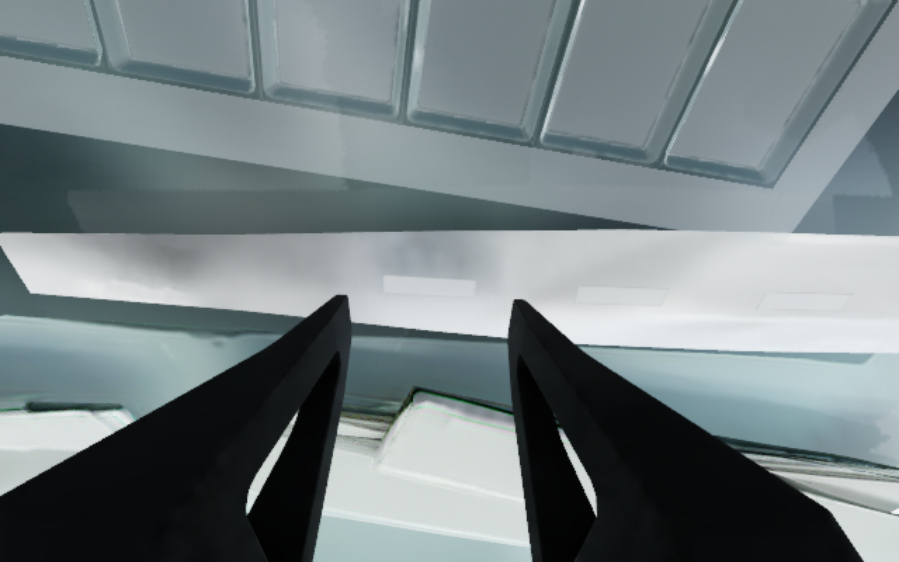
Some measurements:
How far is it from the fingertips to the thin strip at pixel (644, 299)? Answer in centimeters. 6
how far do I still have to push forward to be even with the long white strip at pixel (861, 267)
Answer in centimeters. 1
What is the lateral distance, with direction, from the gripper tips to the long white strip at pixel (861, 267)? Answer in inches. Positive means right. 5
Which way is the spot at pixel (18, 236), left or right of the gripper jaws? left
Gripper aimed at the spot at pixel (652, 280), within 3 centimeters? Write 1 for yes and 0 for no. 0
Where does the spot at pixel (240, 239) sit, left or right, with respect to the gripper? left
